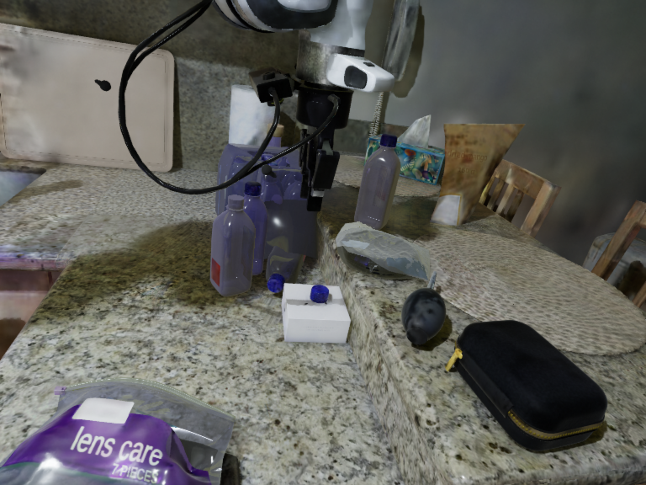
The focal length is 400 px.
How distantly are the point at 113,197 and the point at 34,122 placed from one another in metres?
0.375

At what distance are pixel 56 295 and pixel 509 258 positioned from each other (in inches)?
31.19

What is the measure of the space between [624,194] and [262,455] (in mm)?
1998

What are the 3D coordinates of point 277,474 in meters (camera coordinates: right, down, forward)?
(-0.049, 0.251, 0.432)

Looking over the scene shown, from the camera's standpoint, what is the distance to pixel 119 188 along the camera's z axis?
1.078m

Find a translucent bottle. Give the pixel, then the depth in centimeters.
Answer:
[383, 190], 74.9 centimeters

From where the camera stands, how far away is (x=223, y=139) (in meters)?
1.298

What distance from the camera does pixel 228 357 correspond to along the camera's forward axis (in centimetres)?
57.7

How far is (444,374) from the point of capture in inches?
17.55

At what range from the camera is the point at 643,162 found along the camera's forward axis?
172.5 centimetres

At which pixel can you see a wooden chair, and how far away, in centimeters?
(542, 196), 102.2 centimeters

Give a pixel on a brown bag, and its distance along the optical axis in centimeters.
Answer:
(463,150), 84.1 centimeters

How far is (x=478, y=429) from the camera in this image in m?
0.384

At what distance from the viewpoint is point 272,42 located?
120.1cm

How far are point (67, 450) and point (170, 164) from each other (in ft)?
3.311

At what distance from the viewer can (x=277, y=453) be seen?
1.489 ft

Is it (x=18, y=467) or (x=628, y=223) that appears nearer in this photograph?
(x=18, y=467)

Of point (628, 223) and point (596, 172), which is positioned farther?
point (596, 172)

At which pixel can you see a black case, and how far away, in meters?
(518, 357), 0.397 meters

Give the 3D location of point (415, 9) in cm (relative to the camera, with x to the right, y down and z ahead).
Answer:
(27.5, -69.5, 119.4)
